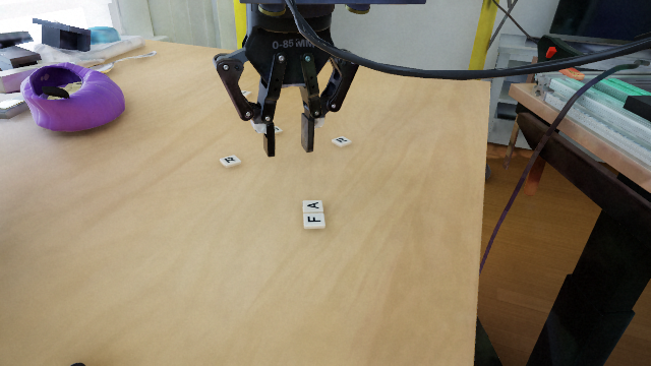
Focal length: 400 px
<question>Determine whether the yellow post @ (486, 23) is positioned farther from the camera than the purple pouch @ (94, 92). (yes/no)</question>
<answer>Yes.</answer>
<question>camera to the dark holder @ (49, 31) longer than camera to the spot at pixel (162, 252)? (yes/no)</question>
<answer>Yes.</answer>
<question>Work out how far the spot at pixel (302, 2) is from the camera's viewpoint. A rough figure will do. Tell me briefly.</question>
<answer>Around 26cm.</answer>
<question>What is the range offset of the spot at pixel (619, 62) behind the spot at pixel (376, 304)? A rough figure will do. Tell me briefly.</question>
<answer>138cm behind.</answer>
